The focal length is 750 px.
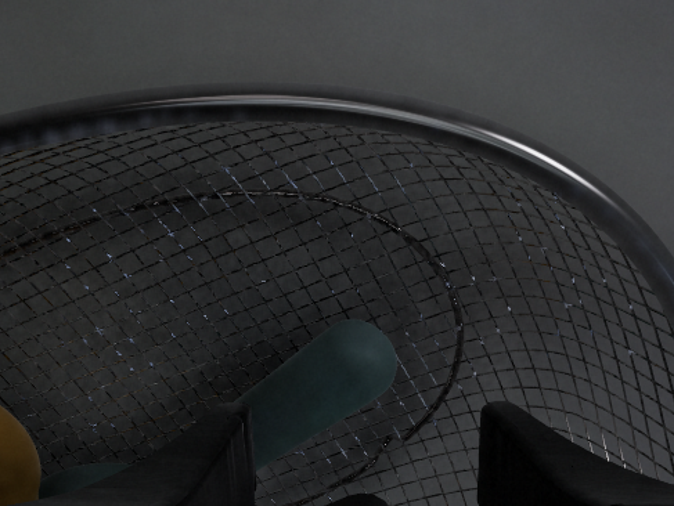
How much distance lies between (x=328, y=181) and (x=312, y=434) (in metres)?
0.073

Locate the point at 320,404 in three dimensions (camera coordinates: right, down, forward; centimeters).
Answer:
(-0.5, 4.2, 20.8)

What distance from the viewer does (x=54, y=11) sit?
186 millimetres

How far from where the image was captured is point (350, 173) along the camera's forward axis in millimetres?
208

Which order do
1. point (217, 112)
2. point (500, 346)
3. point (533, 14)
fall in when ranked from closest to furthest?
point (217, 112) < point (533, 14) < point (500, 346)

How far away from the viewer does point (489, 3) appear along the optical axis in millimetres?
185

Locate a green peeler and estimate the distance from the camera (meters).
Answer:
[342,360], 0.202 meters

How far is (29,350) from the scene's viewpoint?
240mm

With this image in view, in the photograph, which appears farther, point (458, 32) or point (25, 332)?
point (25, 332)

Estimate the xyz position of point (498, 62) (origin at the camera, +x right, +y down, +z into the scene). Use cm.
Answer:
(4.1, -4.9, 19.2)

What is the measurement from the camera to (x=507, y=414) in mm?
138

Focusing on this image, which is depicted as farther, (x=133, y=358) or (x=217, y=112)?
(x=133, y=358)

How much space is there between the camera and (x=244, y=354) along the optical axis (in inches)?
9.49

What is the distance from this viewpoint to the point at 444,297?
0.754 feet

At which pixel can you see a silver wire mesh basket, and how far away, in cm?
[384, 105], 12.7 cm

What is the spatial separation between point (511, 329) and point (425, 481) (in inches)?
2.82

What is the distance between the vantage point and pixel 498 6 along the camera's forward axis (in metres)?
0.185

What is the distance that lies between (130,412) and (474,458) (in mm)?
119

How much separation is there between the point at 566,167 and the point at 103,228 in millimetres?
137
